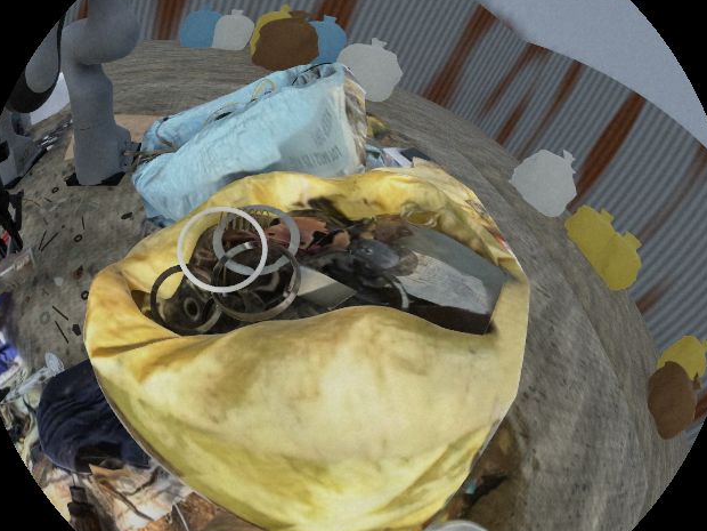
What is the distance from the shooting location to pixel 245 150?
293 mm

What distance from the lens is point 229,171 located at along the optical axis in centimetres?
29.5

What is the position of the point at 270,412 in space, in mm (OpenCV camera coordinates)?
(-42, 75, 116)

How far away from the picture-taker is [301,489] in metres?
0.130

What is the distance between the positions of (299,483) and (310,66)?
620 mm

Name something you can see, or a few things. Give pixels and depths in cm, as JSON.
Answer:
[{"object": "dark oval disc", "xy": [390, 258], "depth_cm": 28.8}, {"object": "white ring", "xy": [241, 284], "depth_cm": 20.6}, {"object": "large dark ring", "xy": [220, 302], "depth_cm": 19.3}, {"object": "brownish-pink flat fragment", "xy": [313, 227], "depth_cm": 29.3}, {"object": "dark flat ring", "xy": [163, 275], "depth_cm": 18.9}]

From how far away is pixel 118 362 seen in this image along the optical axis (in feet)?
0.318

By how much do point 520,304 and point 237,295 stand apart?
350 millimetres

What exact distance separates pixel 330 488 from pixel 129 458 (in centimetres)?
23.8

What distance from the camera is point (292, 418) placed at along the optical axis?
12.0 cm

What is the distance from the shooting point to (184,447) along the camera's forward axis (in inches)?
3.82

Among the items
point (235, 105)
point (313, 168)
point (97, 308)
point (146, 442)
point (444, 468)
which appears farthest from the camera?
point (235, 105)

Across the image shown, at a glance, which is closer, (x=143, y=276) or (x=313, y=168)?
(x=143, y=276)

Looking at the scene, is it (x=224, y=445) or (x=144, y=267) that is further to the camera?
(x=144, y=267)

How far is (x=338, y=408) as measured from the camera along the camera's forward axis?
127 millimetres

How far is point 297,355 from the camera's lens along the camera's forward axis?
0.121 m

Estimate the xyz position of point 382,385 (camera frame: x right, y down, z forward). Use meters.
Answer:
(0.016, 0.067, 0.137)

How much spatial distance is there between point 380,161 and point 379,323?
75.8 cm
